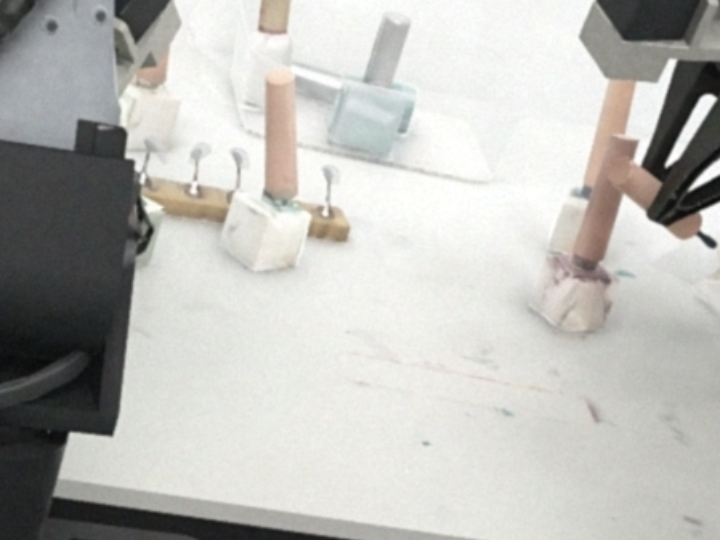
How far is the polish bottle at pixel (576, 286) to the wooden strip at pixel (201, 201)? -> 18.0 centimetres
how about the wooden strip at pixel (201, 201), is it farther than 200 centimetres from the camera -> no
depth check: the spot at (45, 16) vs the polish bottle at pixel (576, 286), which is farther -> the polish bottle at pixel (576, 286)
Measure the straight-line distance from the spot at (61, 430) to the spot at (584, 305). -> 45.9 centimetres
